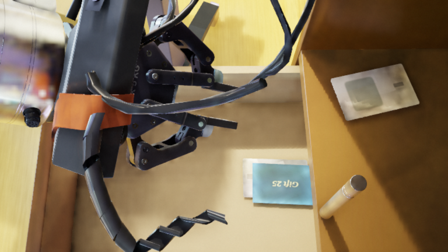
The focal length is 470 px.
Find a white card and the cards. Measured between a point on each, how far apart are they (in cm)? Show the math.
White card: pixel (396, 84), depth ≈ 54.1 cm
Cards: pixel (287, 187), depth ≈ 61.4 cm
Offset across the image ≈ 17.2 cm
Depth offset = 61.4 - 54.1 = 7.3 cm
Total distance = √(offset across the image² + depth offset²) = √(17.2² + 7.3²) = 18.7 cm
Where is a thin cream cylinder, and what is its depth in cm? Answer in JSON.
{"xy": [338, 203], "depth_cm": 42.4}
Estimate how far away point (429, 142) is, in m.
0.52
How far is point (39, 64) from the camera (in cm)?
31.2
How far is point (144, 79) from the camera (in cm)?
39.3
